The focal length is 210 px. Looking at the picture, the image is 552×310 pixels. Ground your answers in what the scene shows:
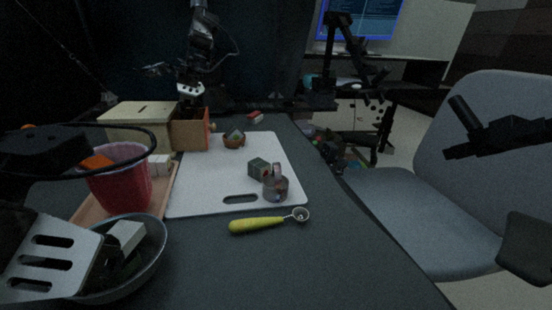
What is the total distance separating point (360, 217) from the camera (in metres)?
0.412

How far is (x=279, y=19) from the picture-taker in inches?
36.16

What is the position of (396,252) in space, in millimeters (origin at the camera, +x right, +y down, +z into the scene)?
(196, 159, 347)

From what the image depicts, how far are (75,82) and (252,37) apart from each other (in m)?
0.684

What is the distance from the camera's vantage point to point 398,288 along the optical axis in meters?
0.297

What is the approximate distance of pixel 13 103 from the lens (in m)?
0.511

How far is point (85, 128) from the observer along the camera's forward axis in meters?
0.696

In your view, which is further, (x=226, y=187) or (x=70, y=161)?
(x=226, y=187)

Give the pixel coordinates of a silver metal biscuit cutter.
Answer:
(279, 192)

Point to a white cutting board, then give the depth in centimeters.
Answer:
(189, 199), 41.9 centimeters

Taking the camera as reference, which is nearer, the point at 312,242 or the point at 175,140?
the point at 312,242

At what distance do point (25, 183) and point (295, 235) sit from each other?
325 millimetres

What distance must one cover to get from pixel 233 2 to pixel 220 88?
37.4 centimetres

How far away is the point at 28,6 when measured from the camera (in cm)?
57.5

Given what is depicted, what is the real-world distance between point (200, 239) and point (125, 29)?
909 mm

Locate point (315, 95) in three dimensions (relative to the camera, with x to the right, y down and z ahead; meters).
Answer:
(0.184, -0.274, 0.983)

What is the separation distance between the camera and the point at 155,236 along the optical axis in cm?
33.1

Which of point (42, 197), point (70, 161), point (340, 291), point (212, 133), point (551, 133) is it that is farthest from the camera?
point (212, 133)

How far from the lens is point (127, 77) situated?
913 millimetres
